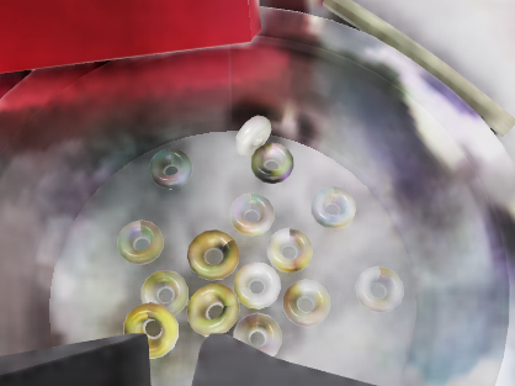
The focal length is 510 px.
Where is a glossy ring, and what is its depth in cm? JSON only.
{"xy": [201, 296], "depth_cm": 10.4}
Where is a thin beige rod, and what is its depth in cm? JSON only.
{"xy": [413, 49], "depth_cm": 10.1}
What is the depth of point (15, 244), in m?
0.10
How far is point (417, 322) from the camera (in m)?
0.11
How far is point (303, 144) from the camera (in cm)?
12.1
